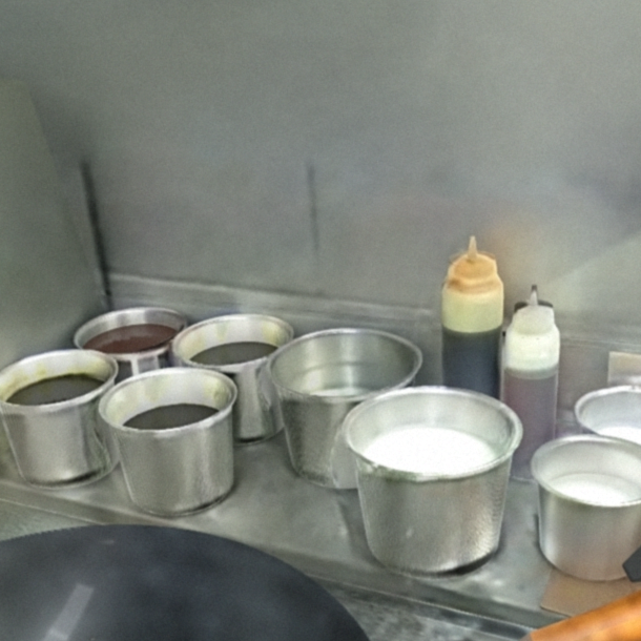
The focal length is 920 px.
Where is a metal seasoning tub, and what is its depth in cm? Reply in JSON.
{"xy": [608, 473], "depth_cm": 92.6}
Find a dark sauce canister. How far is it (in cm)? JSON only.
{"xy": [41, 388], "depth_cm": 116.1}
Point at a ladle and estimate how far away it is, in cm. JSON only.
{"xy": [558, 639], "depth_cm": 52.4}
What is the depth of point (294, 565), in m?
0.939
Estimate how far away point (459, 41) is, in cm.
100.5
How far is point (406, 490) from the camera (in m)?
0.842
